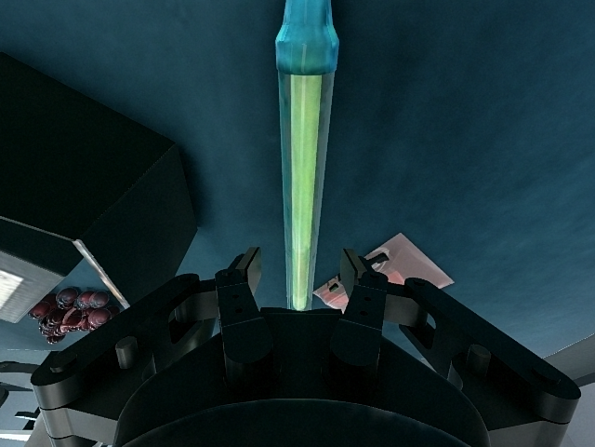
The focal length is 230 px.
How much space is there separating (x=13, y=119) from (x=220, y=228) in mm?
137

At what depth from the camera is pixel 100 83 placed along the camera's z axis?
5.44 inches

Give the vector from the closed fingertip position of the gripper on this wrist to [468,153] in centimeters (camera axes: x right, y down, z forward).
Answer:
(12.0, -7.7, 1.0)

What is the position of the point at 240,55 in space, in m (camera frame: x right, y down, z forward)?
(-0.032, -0.094, 0.128)

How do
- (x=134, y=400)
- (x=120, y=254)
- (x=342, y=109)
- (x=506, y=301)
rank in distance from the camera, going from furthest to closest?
1. (x=506, y=301)
2. (x=342, y=109)
3. (x=120, y=254)
4. (x=134, y=400)

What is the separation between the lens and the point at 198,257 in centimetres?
24.8

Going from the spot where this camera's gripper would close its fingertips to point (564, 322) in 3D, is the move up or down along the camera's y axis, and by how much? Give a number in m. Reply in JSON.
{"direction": "down", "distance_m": 0.118}

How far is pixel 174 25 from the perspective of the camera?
120mm

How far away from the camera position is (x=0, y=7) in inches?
4.58

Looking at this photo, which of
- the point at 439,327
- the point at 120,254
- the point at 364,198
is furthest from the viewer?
the point at 364,198

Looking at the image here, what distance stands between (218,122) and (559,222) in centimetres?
30.2

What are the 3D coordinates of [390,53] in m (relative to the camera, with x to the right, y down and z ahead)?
(0.052, -0.094, 0.126)

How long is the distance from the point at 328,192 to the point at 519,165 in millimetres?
142

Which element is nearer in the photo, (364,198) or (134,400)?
(134,400)

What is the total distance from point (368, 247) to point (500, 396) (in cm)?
17.4

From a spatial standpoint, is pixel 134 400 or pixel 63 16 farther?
pixel 63 16

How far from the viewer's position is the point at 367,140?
15.8 centimetres

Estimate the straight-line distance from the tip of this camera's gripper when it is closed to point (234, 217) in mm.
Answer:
87

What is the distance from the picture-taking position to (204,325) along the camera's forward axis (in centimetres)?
29.2

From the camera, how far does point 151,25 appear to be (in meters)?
0.12

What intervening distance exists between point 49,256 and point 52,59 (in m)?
0.12

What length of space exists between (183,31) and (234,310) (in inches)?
5.70

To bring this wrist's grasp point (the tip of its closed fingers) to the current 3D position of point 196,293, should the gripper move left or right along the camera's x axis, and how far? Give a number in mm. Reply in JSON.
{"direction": "left", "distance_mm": 48}

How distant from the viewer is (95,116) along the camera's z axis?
135 mm

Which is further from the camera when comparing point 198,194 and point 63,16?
point 198,194

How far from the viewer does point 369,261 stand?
9.22 inches

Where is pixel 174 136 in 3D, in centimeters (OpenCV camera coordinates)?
(-8.6, -6.1, 15.9)
